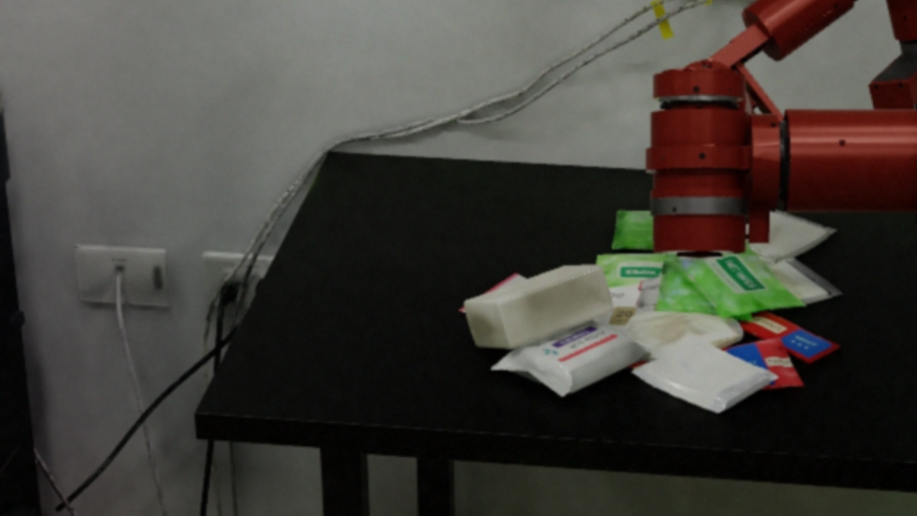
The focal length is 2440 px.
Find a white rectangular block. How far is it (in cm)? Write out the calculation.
Pixel: (503, 311)
Endpoints: (470, 331), (607, 283)
Apparent size = sqrt((607 - 470)**2 + (331 - 283)**2) = 145 px
True size ~ 14.6 cm
Distance from the camera = focal length * true size / apparent size = 2440 * 14.6 / 145 = 245.7 cm
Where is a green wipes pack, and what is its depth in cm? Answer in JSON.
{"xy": [678, 292], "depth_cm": 250.9}
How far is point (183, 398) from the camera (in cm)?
303.4
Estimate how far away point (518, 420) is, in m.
2.312
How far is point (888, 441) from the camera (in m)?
2.280
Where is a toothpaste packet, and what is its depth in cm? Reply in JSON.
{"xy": [758, 356], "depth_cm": 240.5}
